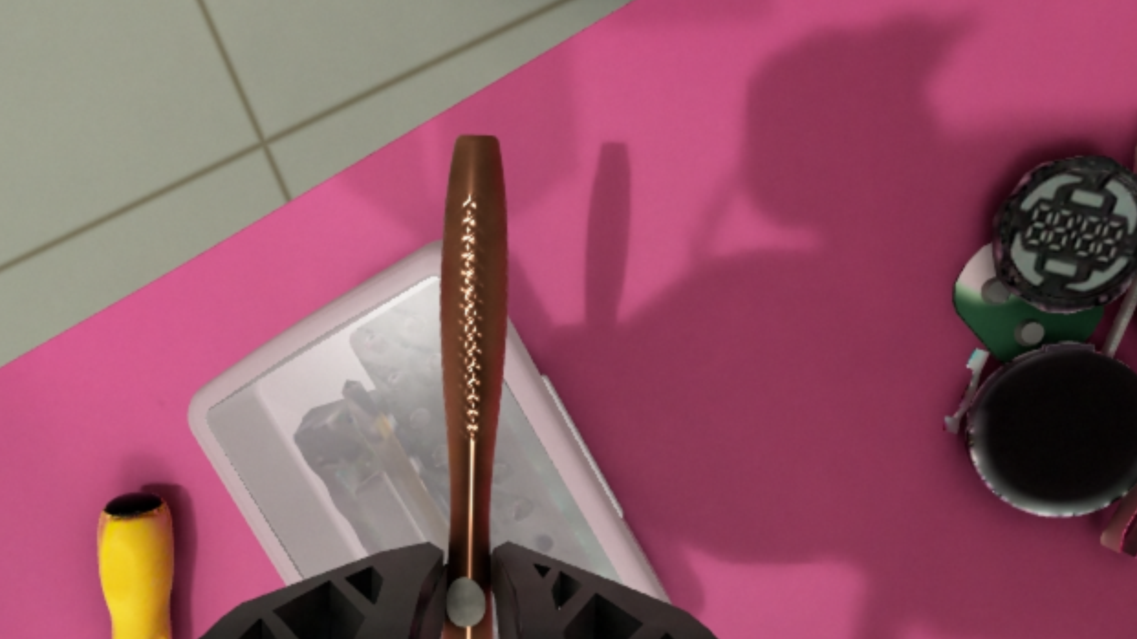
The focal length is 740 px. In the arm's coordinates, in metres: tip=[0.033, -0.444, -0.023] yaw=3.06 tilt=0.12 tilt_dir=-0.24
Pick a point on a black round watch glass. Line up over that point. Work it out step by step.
Black round watch glass: at (1101, 442)
Spot straight below the gripper: (499, 484)
Gap right in the image ~ 0.134 m
Gap up in the image ~ 0.013 m
Image right, in the arm's axes = (cos(yaw), sin(yaw)) = (cos(3.06), sin(3.06)) = (-0.997, 0.082)
Image up, in the arm's axes = (-sin(yaw), cos(yaw)) = (-0.082, -0.997)
Move = gap right * image right + gap up * image up = 0.134 * (-0.997, 0.082) + 0.013 * (-0.082, -0.997) = (-0.135, -0.002) m
Target = tip + move = (0.033, -0.444) + (-0.135, -0.002) = (-0.102, -0.446) m
Length of the move = sqrt((-0.135)**2 + (-0.002)**2) = 0.135 m
Lined up already (within 0.02 m)? 0.135 >= 0.02, so no
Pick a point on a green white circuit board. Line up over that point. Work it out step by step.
Green white circuit board: at (1020, 328)
Spot straight below the gripper: (499, 484)
Gap right in the image ~ 0.115 m
Gap up in the image ~ 0.038 m
Image right, in the arm's axes = (cos(yaw), sin(yaw)) = (cos(3.06), sin(3.06)) = (-0.997, 0.082)
Image up, in the arm's axes = (-sin(yaw), cos(yaw)) = (-0.082, -0.997)
Move = gap right * image right + gap up * image up = 0.115 * (-0.997, 0.082) + 0.038 * (-0.082, -0.997) = (-0.118, -0.028) m
Target = tip + move = (0.033, -0.444) + (-0.118, -0.028) = (-0.085, -0.472) m
Length of the move = sqrt((-0.118)**2 + (-0.028)**2) = 0.121 m
Lined up already (within 0.02 m)? 0.121 >= 0.02, so no
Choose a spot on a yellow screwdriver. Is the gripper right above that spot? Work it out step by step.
Yellow screwdriver: at (130, 605)
Spot straight below the gripper: (499, 484)
Gap right in the image ~ -0.095 m
Gap up in the image ~ -0.045 m
Image right, in the arm's axes = (cos(yaw), sin(yaw)) = (cos(3.06), sin(3.06)) = (-0.997, 0.082)
Image up, in the arm's axes = (-sin(yaw), cos(yaw)) = (-0.082, -0.997)
Move = gap right * image right + gap up * image up = -0.095 * (-0.997, 0.082) + (-0.045) * (-0.082, -0.997) = (0.098, 0.037) m
Target = tip + move = (0.033, -0.444) + (0.098, 0.037) = (0.131, -0.407) m
Length of the move = sqrt(0.098**2 + 0.037**2) = 0.105 m
Lined up (within 0.02 m)? 0.105 >= 0.02, so no
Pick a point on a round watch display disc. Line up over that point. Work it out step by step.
Round watch display disc: at (1068, 216)
Spot straight below the gripper: (499, 484)
Gap right in the image ~ 0.119 m
Gap up in the image ~ 0.063 m
Image right, in the arm's axes = (cos(yaw), sin(yaw)) = (cos(3.06), sin(3.06)) = (-0.997, 0.082)
Image up, in the arm's axes = (-sin(yaw), cos(yaw)) = (-0.082, -0.997)
Move = gap right * image right + gap up * image up = 0.119 * (-0.997, 0.082) + 0.063 * (-0.082, -0.997) = (-0.124, -0.053) m
Target = tip + move = (0.033, -0.444) + (-0.124, -0.053) = (-0.091, -0.497) m
Length of the move = sqrt((-0.124)**2 + (-0.053)**2) = 0.135 m
Lined up already (within 0.02 m)? 0.135 >= 0.02, so no
